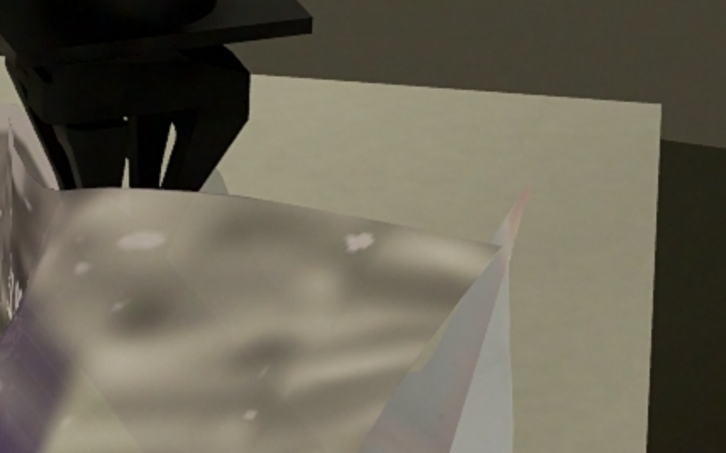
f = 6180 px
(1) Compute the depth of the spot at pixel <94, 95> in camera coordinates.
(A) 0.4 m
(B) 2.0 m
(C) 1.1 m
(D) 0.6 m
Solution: B
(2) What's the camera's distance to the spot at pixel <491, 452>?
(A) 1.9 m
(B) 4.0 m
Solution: A
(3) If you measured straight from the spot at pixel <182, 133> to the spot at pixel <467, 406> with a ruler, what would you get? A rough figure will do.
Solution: 0.2 m.
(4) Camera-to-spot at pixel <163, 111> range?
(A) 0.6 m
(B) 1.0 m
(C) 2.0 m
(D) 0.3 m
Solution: C
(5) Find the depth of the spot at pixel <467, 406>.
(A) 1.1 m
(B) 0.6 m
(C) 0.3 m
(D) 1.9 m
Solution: D
